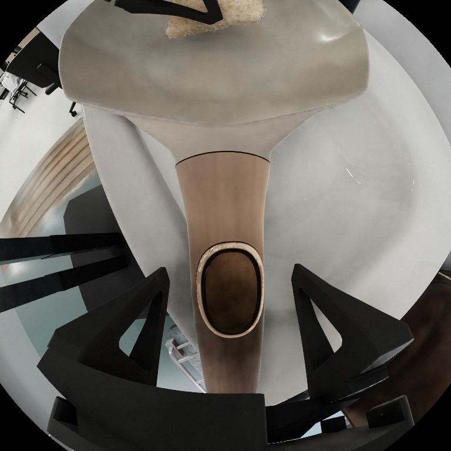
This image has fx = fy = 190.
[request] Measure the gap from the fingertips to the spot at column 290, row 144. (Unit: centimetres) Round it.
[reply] 21 centimeters.
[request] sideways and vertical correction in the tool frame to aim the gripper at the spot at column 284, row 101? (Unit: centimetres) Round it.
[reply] Right 5 centimeters; up 11 centimeters.
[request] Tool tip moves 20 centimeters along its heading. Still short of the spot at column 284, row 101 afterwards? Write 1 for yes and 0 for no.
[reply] 0
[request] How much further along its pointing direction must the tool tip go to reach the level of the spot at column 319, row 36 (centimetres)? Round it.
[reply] 15 centimeters.
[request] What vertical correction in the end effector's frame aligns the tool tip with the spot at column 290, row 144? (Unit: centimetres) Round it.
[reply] Up 6 centimeters.
